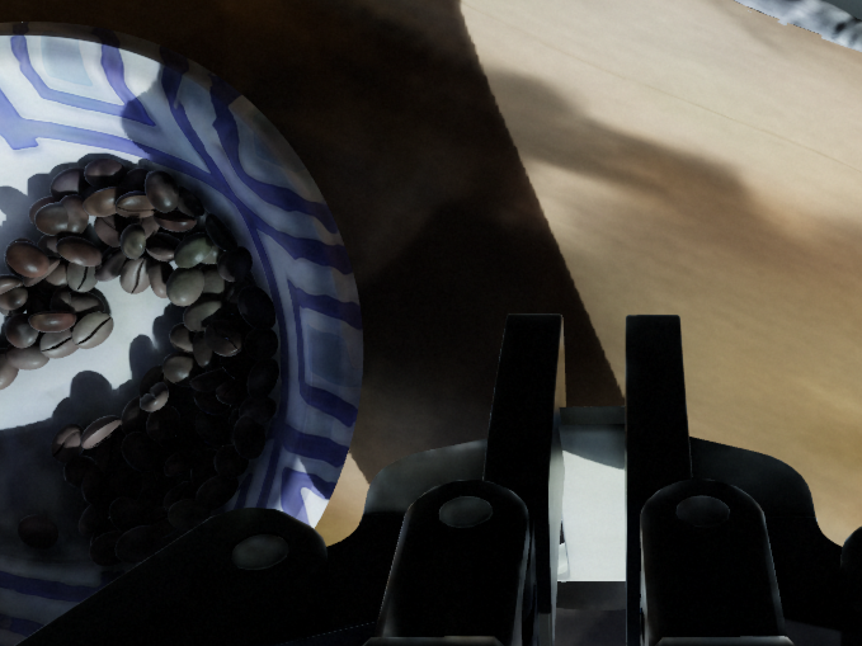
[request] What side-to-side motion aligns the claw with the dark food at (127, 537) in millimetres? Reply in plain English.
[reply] It comes to 112 millimeters to the left.
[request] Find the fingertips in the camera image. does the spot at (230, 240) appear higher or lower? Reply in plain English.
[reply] The spot at (230, 240) is higher in the camera image.
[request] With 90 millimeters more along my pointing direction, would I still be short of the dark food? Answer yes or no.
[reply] yes
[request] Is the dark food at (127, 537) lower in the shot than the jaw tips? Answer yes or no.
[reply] Yes.
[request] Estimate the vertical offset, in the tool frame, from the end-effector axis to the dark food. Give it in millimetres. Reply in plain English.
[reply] About 114 millimeters down.
